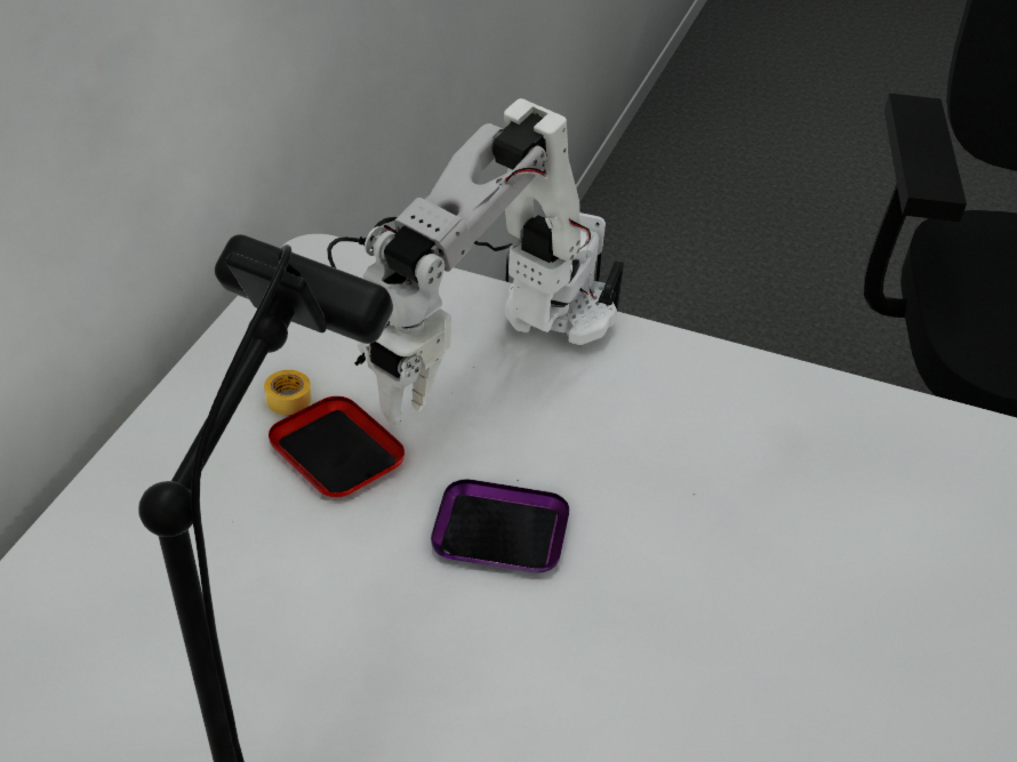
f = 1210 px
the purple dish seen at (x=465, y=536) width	11 cm
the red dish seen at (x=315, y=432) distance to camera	108 cm
